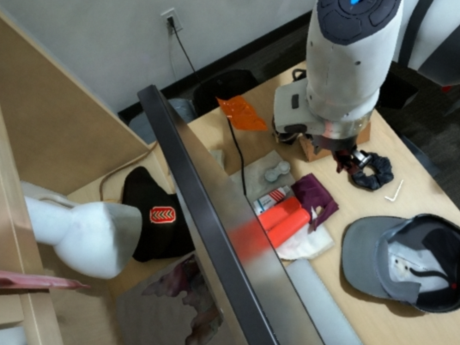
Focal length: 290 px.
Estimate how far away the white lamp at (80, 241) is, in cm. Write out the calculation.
Physical span ≈ 9.3 cm
Edge pixels: (78, 271), (83, 204)
Span in pixels = √((83 − 78)² + (271 − 204)²) = 67 px
Distance = focal length × physical span / span in pixels = 290 × 9.3 / 67 = 40.3 cm
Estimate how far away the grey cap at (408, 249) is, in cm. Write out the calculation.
Physical span ≈ 17.9 cm
Edge pixels: (404, 304), (411, 218)
Span in pixels = √((411 − 404)² + (304 − 218)²) = 86 px
Distance = focal length × physical span / span in pixels = 290 × 17.9 / 86 = 60.4 cm
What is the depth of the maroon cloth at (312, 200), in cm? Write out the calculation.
Physical span ≈ 11.5 cm
Edge pixels: (297, 180), (327, 218)
Span in pixels = √((327 − 297)² + (218 − 180)²) = 48 px
Distance = focal length × physical span / span in pixels = 290 × 11.5 / 48 = 69.5 cm
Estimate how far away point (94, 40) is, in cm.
125.7
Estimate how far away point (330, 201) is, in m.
0.69
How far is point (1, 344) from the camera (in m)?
0.18
